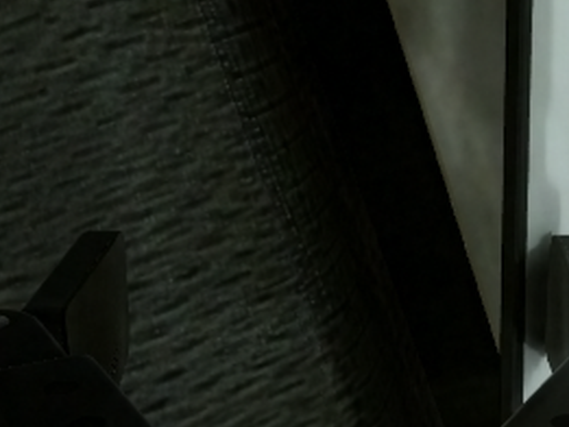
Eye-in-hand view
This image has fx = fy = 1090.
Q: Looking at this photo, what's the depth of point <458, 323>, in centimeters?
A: 88.0 centimetres.
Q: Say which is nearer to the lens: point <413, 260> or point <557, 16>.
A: Point <557, 16>.
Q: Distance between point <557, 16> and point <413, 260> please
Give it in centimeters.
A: 71.3 centimetres.
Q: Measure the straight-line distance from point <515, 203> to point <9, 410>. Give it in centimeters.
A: 8.4 centimetres.
